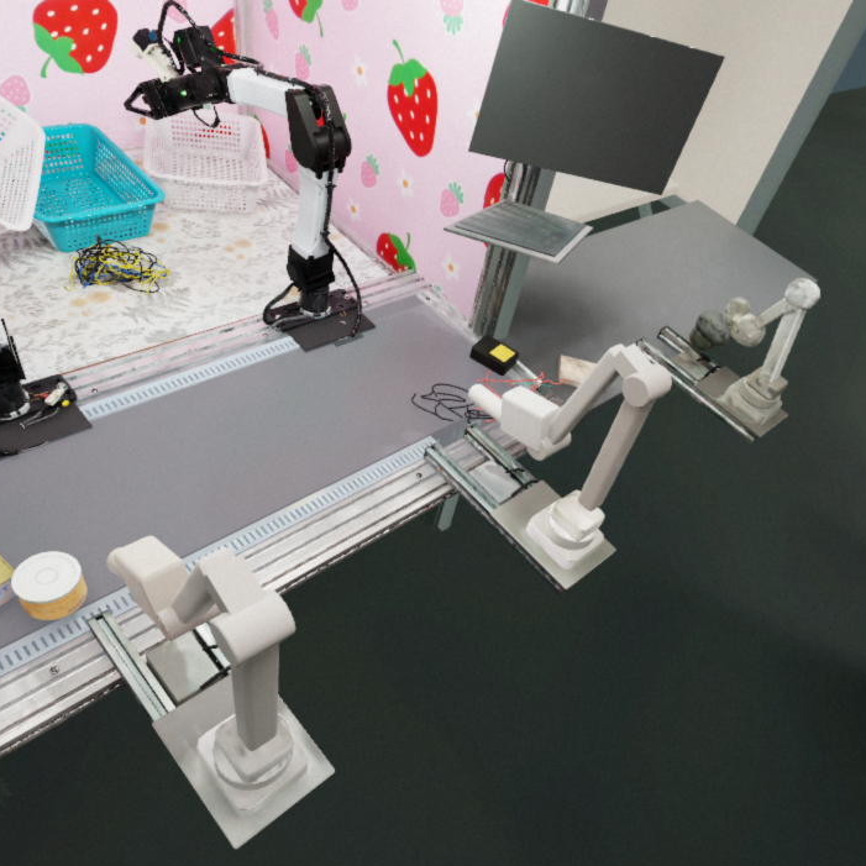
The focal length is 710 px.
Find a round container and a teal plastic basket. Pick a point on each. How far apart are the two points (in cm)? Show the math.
Round container: pixel (52, 582), depth ≈ 98.2 cm
Teal plastic basket: pixel (140, 225), depth ≈ 156.9 cm
Gap in the image plane ≈ 72.7 cm
Depth gap = 156.9 - 98.2 = 58.7 cm
Straight-line distance = √(gap in the image plane² + depth gap²) = √(72.7² + 58.7²) = 93.4 cm
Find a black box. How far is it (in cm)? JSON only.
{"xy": [492, 360], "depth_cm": 158.0}
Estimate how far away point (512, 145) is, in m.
1.247
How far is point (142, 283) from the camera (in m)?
1.507
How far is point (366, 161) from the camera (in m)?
1.726
